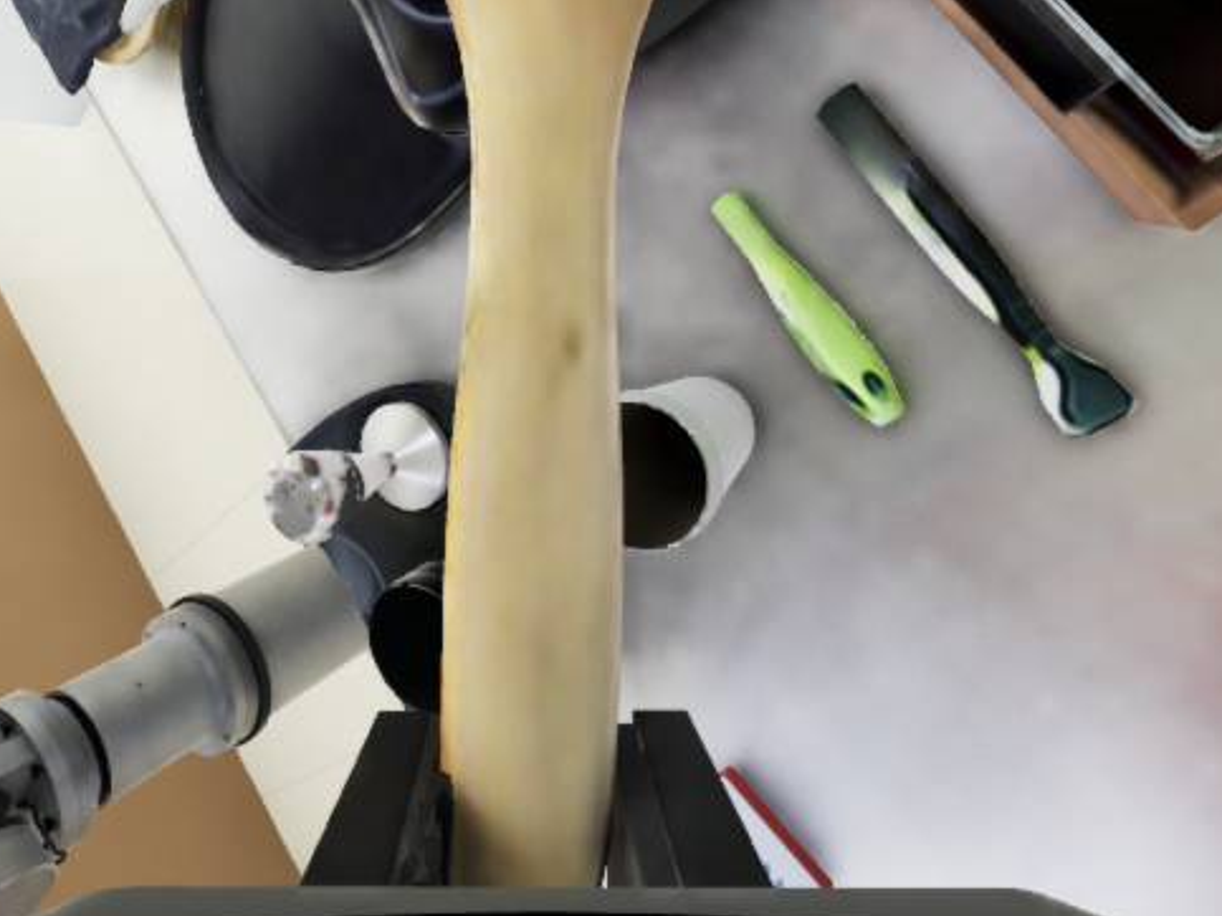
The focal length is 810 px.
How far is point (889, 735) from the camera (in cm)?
32.7
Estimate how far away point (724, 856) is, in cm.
6.8
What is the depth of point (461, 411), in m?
0.077
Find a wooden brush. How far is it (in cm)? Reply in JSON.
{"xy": [530, 747], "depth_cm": 7.6}
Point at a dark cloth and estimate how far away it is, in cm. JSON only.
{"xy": [59, 16], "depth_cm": 48.4}
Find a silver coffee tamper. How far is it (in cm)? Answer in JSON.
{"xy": [312, 509], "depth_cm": 35.2}
